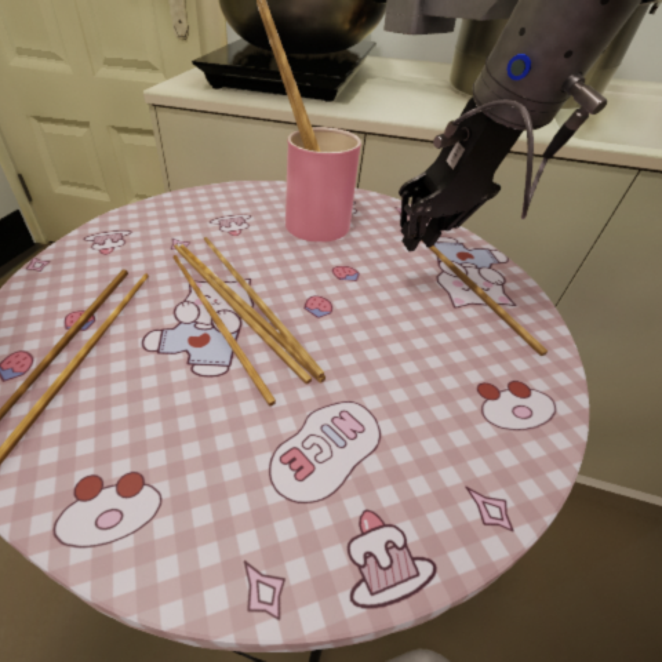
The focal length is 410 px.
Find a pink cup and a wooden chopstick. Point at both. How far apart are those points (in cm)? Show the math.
Pink cup: pixel (333, 166), depth ≈ 45.1 cm
Wooden chopstick: pixel (185, 272), depth ≈ 45.5 cm
Difference in the image plane ≈ 20.0 cm
Depth difference = 45.5 − 45.1 = 0.4 cm
Straight-line distance = √(difference in the image plane² + depth difference²) = √(20.0² + 0.4²) = 20.0 cm
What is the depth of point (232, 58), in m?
0.750
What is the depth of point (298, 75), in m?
0.690
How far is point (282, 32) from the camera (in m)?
0.720
